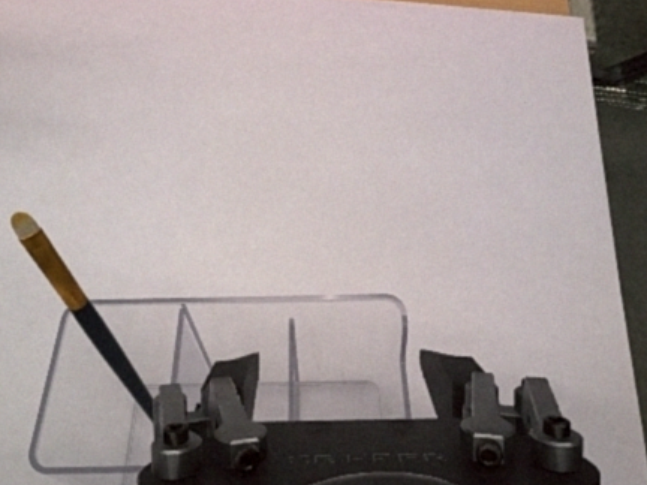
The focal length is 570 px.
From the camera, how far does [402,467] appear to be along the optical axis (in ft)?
0.381

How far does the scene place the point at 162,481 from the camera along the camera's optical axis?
11.1 cm

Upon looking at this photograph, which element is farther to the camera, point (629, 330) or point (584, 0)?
point (584, 0)

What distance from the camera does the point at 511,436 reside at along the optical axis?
0.385 ft

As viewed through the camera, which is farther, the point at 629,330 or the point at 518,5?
the point at 629,330

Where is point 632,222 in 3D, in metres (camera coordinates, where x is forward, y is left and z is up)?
(1.194, -0.640, 0.042)

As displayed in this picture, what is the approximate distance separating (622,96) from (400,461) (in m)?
1.454

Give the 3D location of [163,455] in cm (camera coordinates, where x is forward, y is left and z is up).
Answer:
(11.0, 3.1, -4.1)

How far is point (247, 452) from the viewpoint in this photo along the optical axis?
11.2 cm

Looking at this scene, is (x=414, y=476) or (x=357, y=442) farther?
(x=357, y=442)

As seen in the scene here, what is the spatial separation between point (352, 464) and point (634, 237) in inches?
48.40

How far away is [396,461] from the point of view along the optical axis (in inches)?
4.67

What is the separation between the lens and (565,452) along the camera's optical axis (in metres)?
0.112

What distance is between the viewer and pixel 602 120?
134.8 cm

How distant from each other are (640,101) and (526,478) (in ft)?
4.820

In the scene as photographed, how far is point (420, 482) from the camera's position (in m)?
0.087

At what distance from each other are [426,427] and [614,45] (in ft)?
5.387

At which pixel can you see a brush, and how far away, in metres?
[81,309], 0.203 metres
